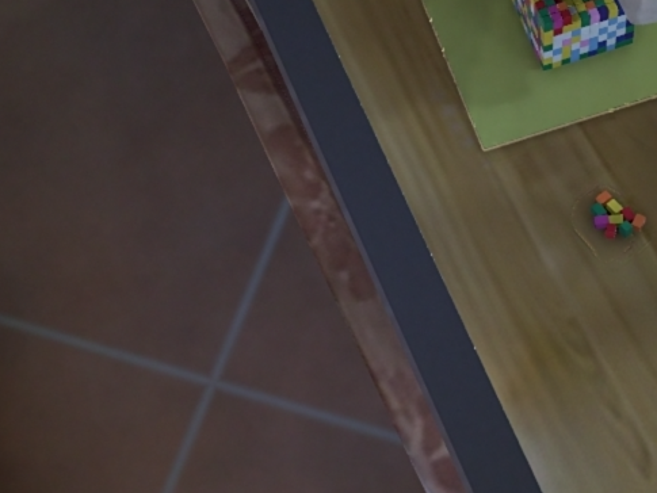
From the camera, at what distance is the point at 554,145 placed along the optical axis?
4.309 feet

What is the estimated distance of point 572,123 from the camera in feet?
4.329

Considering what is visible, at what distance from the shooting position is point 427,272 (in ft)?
2.796

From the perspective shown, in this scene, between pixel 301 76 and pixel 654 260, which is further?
pixel 654 260

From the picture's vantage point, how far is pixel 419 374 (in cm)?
83.3

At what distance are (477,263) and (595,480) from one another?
7.86 inches

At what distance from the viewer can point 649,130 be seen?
1.310 m

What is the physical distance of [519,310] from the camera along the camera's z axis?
1249mm

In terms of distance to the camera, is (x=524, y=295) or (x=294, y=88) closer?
(x=294, y=88)

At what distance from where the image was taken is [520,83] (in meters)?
1.340

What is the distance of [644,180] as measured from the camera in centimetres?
129.0

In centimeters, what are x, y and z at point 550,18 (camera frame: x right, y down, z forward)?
(17.9, -18.4, 128.5)

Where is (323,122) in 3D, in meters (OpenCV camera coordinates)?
(-0.003, -0.070, 0.901)

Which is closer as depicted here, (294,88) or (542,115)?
(294,88)

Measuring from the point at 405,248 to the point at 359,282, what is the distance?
430 millimetres

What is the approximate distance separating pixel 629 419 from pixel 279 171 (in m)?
0.360

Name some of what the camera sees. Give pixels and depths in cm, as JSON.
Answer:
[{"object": "yellow-green board", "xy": [472, 39], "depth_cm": 136.5}]

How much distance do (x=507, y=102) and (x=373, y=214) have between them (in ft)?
1.604
